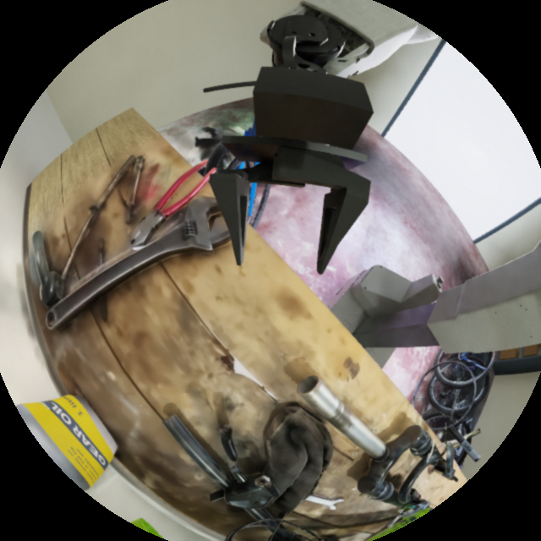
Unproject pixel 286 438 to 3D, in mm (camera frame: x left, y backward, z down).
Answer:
(-20, -182, 204)

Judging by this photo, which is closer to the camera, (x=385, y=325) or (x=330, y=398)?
(x=330, y=398)

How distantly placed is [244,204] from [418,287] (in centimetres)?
94.4

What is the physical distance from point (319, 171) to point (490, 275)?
61.2cm

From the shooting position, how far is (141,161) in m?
0.308

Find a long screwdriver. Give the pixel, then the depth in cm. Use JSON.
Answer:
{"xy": [132, 157], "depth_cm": 29.7}

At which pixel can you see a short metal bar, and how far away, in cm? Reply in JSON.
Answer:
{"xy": [133, 188], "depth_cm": 28.0}

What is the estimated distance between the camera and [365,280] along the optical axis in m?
0.960

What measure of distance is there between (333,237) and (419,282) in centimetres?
94.2

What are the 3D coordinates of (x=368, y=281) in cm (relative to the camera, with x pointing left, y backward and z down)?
(-51.3, -95.1, 5.5)

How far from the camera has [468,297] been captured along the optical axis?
1.170 feet

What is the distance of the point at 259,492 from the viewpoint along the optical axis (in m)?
0.132

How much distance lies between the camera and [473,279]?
0.375 metres

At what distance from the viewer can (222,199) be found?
13.0 cm

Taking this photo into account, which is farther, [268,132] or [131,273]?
[131,273]

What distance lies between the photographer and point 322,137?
0.067m

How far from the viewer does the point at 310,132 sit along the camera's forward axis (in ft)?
0.214

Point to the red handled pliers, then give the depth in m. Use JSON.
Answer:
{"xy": [145, 232], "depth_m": 0.254}

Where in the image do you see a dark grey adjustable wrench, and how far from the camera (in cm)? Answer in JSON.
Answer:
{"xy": [200, 214], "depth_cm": 26.8}

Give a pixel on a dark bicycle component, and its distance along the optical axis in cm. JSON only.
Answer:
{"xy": [234, 492], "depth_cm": 12.9}

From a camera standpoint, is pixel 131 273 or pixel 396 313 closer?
pixel 131 273

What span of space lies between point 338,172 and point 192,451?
0.322 m
